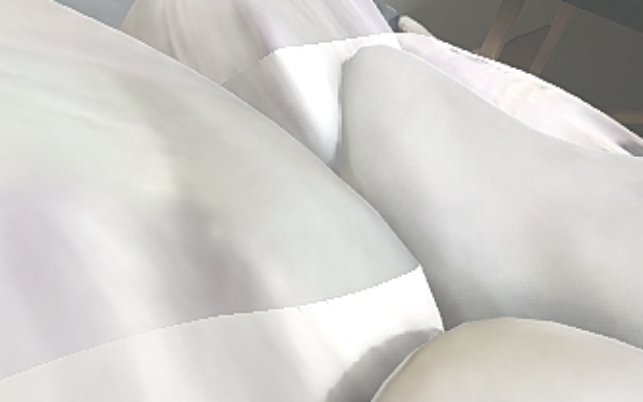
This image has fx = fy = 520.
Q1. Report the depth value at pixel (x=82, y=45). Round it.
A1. 0.09 m

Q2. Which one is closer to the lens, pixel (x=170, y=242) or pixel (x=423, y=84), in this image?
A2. pixel (x=170, y=242)

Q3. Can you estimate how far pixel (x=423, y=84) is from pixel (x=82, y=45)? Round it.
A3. 0.06 m

